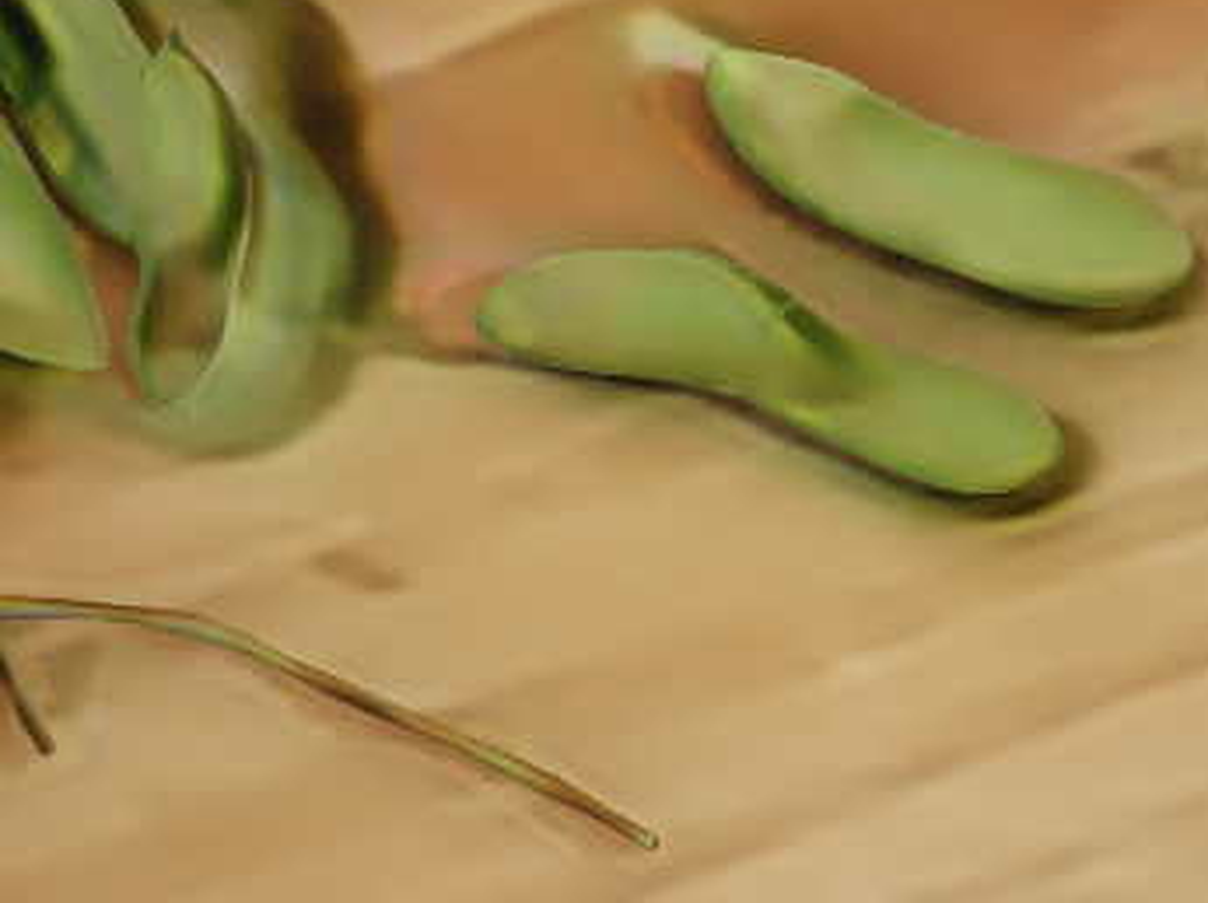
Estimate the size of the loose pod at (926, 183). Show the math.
Actual span: about 4.4 cm
Endpoints: (711, 104), (1186, 279)
Span in the image = sqrt((1186 - 711)^2 + (279 - 104)^2) = 506 px
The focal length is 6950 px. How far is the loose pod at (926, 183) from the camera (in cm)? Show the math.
Depth = focal length * actual span / span in the image = 6950 * 4.4 / 506 = 60.4 cm
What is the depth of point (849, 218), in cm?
58.5
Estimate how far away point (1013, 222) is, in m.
0.580
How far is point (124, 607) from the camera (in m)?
0.566
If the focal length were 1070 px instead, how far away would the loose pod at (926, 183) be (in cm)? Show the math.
Depth = focal length * actual span / span in the image = 1070 * 4.4 / 506 = 9.3 cm
